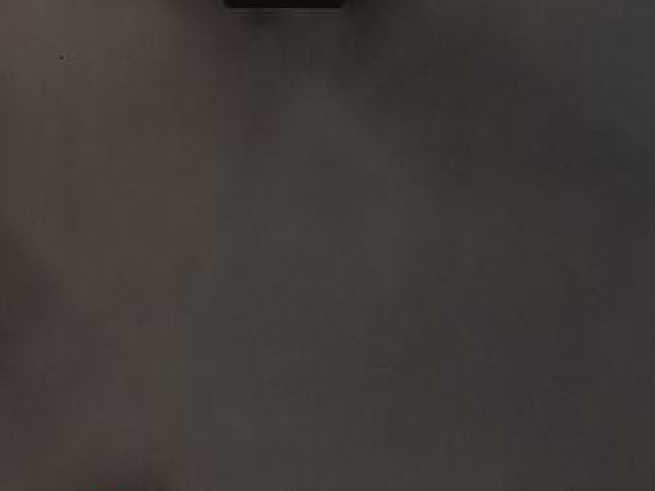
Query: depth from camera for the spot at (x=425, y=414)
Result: approximately 258 mm
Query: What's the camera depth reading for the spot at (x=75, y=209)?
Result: approximately 252 mm
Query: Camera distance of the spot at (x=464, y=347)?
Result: approximately 260 mm
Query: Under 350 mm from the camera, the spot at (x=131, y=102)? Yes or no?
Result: yes
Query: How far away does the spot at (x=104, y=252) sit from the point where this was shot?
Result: approximately 252 mm
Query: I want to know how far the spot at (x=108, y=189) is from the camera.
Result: approximately 254 mm
